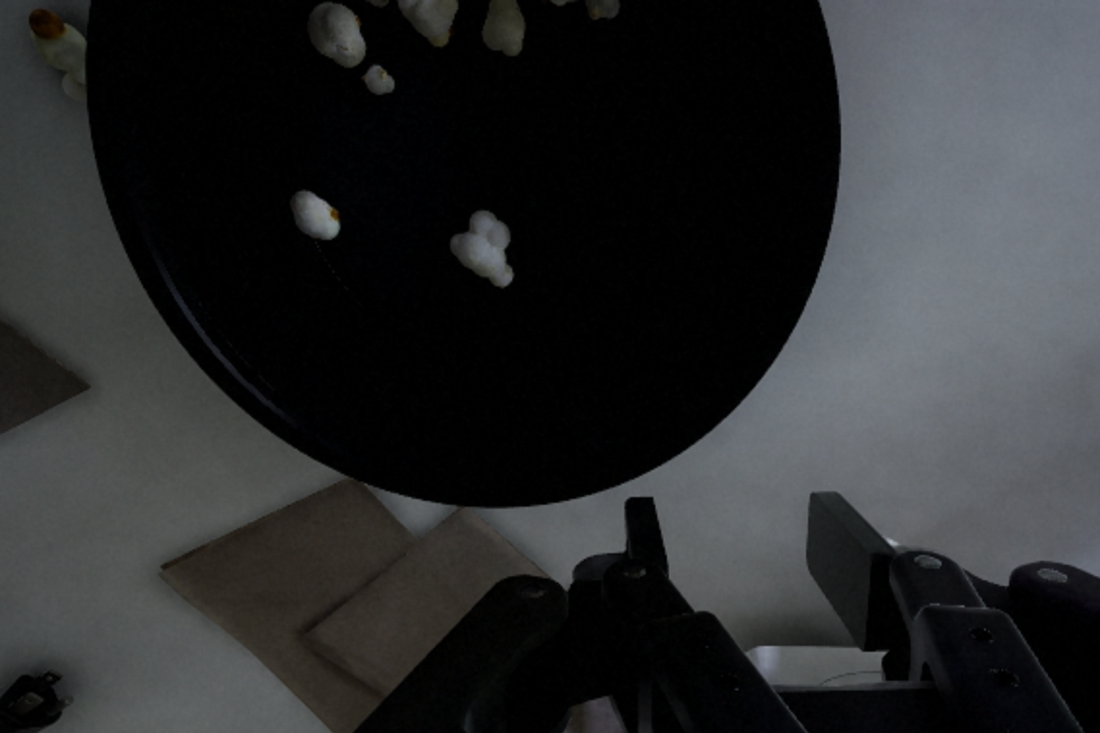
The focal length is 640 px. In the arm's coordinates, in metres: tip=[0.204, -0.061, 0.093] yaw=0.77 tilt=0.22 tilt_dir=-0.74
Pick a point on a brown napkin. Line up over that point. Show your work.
Brown napkin: pixel (321, 559)
Going straight down, the gripper lands at: (679, 386)
Error right in the picture: about -0.152 m
Error up in the picture: about -0.074 m
Picture right, in the arm's axes = (cos(yaw), sin(yaw)) = (cos(0.77), sin(0.77)) = (0.718, 0.696)
Picture up, in the arm's axes = (-sin(yaw), cos(yaw)) = (-0.696, 0.718)
Move = error right * picture right + error up * picture up = -0.152 * (0.718, 0.696) + (-0.074) * (-0.696, 0.718) = (-0.058, -0.159) m
Target = tip + move = (0.204, -0.061) + (-0.058, -0.159) = (0.146, -0.220) m
Length of the move = sqrt((-0.058)^2 + (-0.159)^2) = 0.169 m
Lined up to begin with (within 0.02 m)? 0.169 >= 0.02, so no
